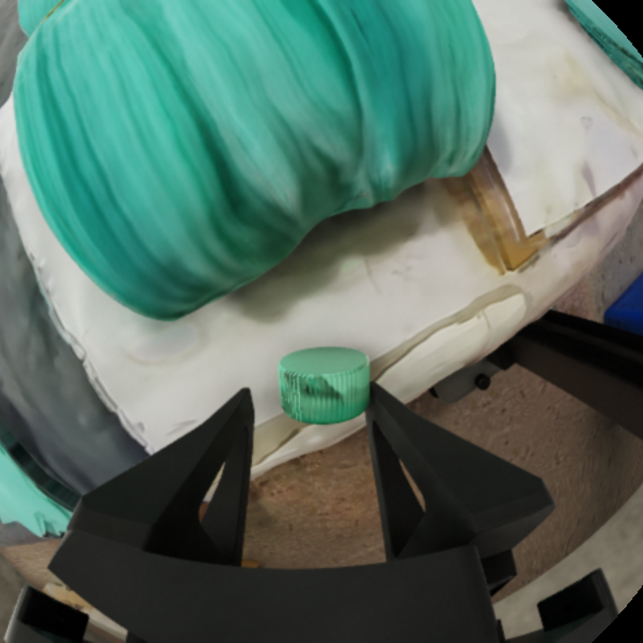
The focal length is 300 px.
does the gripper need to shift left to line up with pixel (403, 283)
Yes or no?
No.
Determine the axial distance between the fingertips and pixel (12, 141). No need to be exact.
Close to 4 cm.
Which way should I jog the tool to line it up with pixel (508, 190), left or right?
Right, that's it.
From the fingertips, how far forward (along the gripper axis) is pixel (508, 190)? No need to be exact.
2 cm or so.
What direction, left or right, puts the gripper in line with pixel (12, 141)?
Left for pixel (12, 141).
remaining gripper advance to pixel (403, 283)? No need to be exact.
2 cm along the approach axis.
